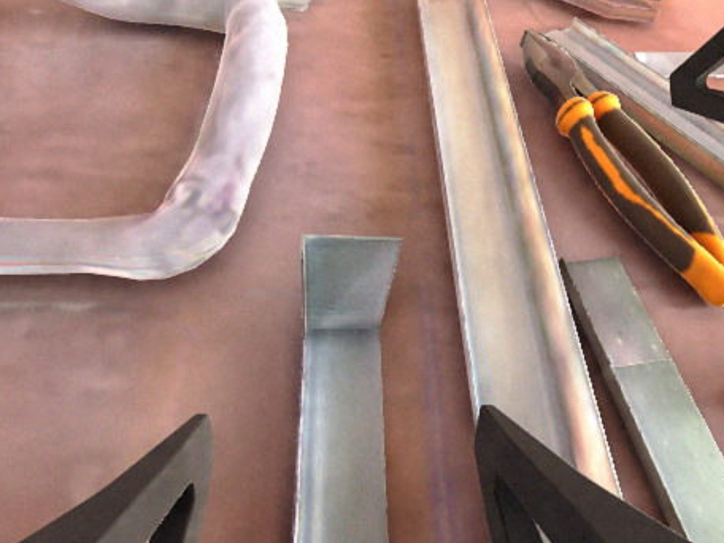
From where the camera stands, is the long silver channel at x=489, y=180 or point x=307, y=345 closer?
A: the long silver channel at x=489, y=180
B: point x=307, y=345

B

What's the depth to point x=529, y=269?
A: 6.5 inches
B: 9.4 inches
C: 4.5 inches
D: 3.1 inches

B

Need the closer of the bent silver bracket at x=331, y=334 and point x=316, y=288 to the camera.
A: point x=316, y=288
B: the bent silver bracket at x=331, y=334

A

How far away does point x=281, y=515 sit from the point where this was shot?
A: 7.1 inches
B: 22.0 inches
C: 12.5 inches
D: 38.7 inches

A

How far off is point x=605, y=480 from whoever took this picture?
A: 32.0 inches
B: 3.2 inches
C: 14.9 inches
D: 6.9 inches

D

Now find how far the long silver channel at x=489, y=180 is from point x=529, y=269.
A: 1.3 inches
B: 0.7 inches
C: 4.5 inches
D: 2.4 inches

D

